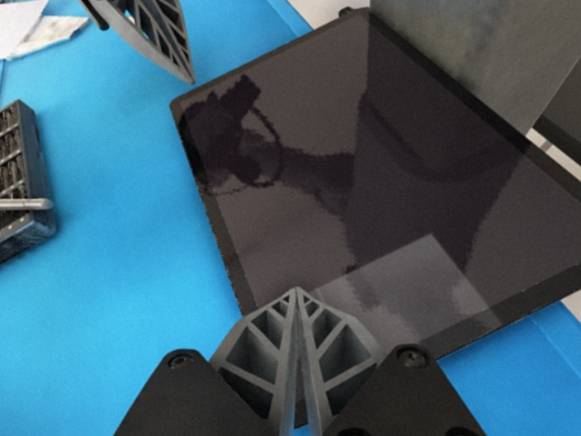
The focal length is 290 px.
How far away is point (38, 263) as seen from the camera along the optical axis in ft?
0.626

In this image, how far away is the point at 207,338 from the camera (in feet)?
0.473

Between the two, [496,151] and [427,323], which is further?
[496,151]

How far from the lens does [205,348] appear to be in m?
0.142

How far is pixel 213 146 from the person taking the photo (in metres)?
0.195

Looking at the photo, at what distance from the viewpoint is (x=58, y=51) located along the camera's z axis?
334mm

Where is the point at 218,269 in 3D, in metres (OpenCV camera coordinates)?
(-0.041, 0.030, 0.163)

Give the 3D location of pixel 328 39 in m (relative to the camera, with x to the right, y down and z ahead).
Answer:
(0.027, -0.128, 0.226)

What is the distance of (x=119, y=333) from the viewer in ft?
0.509

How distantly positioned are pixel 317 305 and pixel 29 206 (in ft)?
0.662

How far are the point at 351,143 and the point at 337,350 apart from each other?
0.420 feet

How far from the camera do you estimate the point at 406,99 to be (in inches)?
7.16

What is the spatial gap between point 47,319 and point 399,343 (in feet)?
0.644

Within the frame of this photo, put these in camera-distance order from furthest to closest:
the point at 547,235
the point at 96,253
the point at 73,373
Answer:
the point at 96,253 > the point at 73,373 > the point at 547,235

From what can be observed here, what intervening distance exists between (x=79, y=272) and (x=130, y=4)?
17.3 cm

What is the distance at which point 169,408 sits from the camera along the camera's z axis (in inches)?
1.73

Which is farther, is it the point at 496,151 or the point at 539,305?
the point at 496,151

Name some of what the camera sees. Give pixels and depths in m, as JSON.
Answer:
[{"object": "grey screwdriver", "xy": [10, 203], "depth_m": 0.189}, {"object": "whitish flat sheet", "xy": [33, 41], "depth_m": 0.346}]
